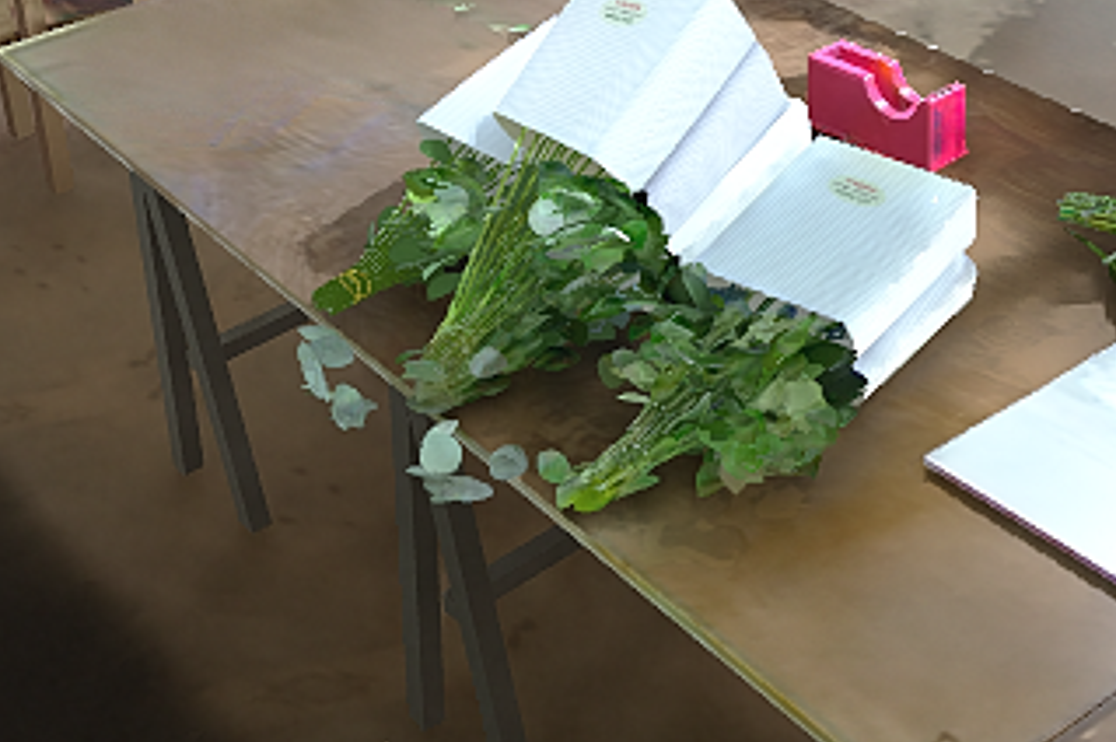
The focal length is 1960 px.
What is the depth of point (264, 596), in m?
2.856
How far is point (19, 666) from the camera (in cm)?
275.9
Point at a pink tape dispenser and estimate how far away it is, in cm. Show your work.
Location: (837, 78)
Edge pixels: (808, 76), (965, 138)
Apparent size = sqrt((965 - 808)**2 + (138 - 76)**2) = 169 px
Real size ~ 20.4 cm
Distance from the camera = focal length * real size / apparent size = 1960 * 20.4 / 169 = 236.6 cm
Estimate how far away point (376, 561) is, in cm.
290.9
